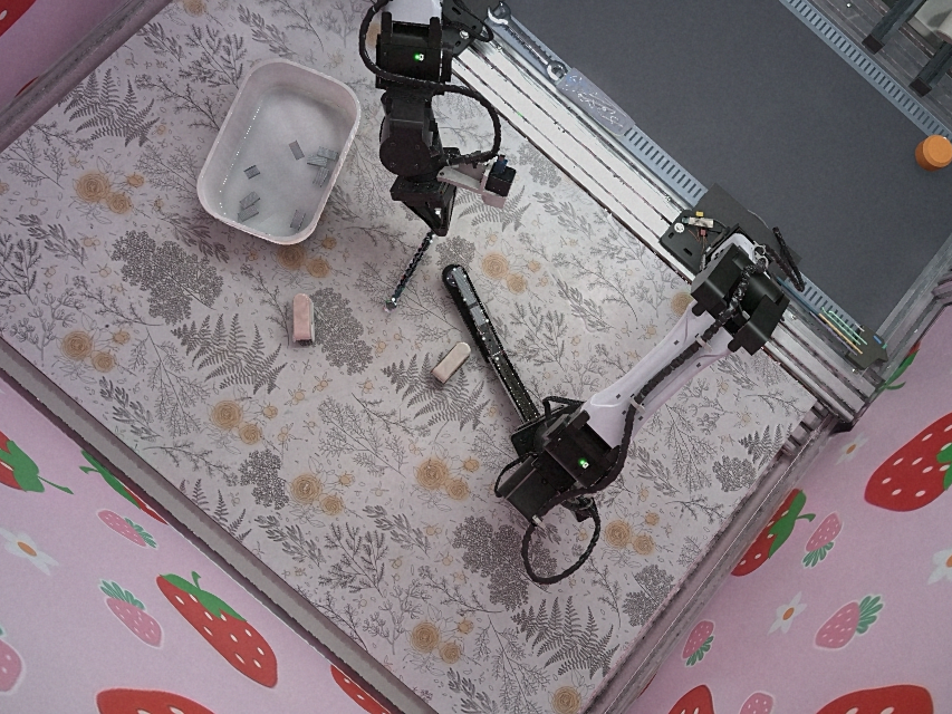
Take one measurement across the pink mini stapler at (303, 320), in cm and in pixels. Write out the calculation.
True size ~ 6.2 cm
Opposite edges: (303, 293), (303, 338)
Size in the image = 338 - 293 = 45 px
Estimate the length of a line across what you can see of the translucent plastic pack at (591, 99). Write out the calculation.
True size ~ 12.6 cm
Opposite edges: (564, 77), (628, 130)
Size in the image = sqrt((628 - 564)**2 + (130 - 77)**2) = 83 px
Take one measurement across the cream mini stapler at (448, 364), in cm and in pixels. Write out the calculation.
True size ~ 6.3 cm
Opposite edges: (437, 378), (467, 344)
Size in the image = sqrt((467 - 437)**2 + (378 - 344)**2) = 45 px
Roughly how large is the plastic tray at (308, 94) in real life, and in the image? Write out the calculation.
True size ~ 24.6 cm
Opposite edges: (244, 230), (314, 70)
Size in the image = sqrt((314 - 244)**2 + (230 - 70)**2) = 175 px
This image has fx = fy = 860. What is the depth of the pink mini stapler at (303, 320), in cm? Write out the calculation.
Depth = focal length * true size / size in the image = 860 * 6.2 / 45 = 118.5 cm
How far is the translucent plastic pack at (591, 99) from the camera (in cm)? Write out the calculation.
Depth = focal length * true size / size in the image = 860 * 12.6 / 83 = 130.6 cm
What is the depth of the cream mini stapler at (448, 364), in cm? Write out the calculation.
Depth = focal length * true size / size in the image = 860 * 6.3 / 45 = 120.4 cm
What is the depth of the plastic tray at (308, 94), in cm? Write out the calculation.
Depth = focal length * true size / size in the image = 860 * 24.6 / 175 = 120.9 cm
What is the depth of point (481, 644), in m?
1.196
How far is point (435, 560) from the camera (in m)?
1.201
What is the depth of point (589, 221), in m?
1.306
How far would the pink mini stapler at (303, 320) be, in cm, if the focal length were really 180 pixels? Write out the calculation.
Depth = focal length * true size / size in the image = 180 * 6.2 / 45 = 24.8 cm
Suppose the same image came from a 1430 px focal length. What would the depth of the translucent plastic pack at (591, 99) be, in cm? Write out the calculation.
Depth = focal length * true size / size in the image = 1430 * 12.6 / 83 = 217.1 cm
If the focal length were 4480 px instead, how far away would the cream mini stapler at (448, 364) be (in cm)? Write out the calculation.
Depth = focal length * true size / size in the image = 4480 * 6.3 / 45 = 627.2 cm
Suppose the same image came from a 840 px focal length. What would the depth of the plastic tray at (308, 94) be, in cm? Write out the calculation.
Depth = focal length * true size / size in the image = 840 * 24.6 / 175 = 118.1 cm
